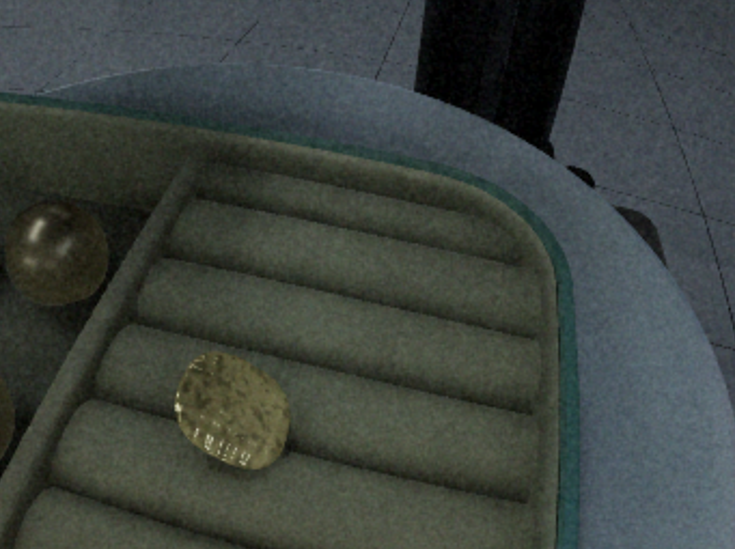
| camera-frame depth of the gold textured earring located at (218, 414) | 0.07 m. |
